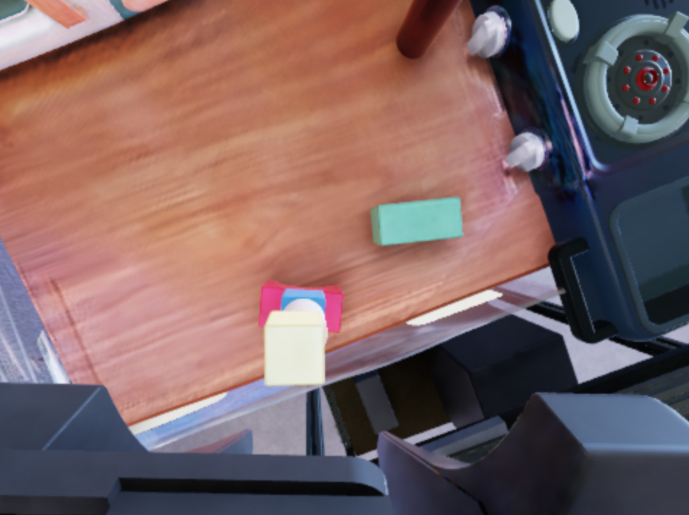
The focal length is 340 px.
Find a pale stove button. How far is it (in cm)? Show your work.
Position in the image: (559, 19)
Opposite edges: (553, 0), (572, 37)
Span in pixels = √((572 − 553)² + (37 − 0)²) = 42 px
Physical span ≈ 2.8 cm
Distance from the camera = focal length × physical span ÷ span in pixels = 340 × 2.8 ÷ 42 = 22.7 cm
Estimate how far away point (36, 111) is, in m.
0.26
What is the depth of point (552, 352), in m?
0.53
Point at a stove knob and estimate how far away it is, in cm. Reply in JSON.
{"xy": [480, 39], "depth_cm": 25.2}
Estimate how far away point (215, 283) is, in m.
0.28
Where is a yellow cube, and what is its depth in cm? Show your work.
Position in the image: (283, 365)
Opposite edges: (294, 311), (294, 385)
Span in pixels = 385 − 311 = 74 px
Physical span ≈ 3.6 cm
Distance from the camera = focal length × physical span ÷ span in pixels = 340 × 3.6 ÷ 74 = 16.5 cm
